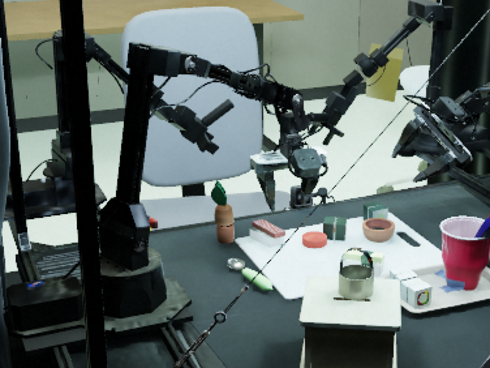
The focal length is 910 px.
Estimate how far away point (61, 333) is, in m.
1.456
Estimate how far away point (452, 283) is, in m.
1.663
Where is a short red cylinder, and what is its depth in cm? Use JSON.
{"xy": [318, 240], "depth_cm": 180.3}
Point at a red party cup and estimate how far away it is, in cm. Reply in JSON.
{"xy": [459, 270], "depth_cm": 164.1}
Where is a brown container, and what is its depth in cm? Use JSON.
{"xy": [370, 230], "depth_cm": 182.7}
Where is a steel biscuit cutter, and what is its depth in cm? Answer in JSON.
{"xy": [353, 283], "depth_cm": 138.9}
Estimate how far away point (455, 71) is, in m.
2.561
